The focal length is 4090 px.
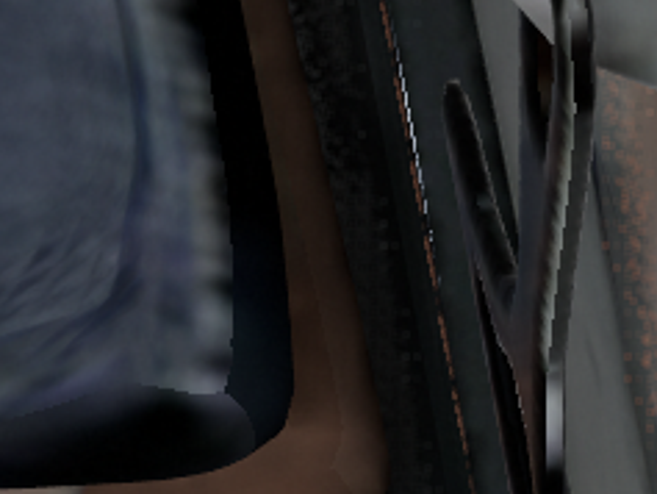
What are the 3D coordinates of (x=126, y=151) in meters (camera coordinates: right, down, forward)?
(-0.043, -0.020, 0.877)

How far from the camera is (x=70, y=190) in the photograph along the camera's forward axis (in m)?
0.866

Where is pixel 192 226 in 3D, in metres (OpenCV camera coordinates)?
(-0.029, -0.004, 0.881)

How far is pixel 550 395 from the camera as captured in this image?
0.602 metres

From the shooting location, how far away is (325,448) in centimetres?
94.2

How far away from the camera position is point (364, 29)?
1.038m

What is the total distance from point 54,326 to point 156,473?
0.060m

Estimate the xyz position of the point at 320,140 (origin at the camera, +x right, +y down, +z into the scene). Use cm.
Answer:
(-0.2, -2.7, 102.9)

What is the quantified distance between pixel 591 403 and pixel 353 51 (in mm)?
272

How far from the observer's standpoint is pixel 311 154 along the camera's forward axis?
0.982 meters

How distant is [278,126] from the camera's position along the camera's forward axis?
3.203 feet

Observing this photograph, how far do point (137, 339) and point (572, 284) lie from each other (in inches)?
11.76

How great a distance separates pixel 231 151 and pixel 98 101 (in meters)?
0.035

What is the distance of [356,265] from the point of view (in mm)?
1012

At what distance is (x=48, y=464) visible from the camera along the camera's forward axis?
88.6 cm

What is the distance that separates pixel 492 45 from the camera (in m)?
0.893
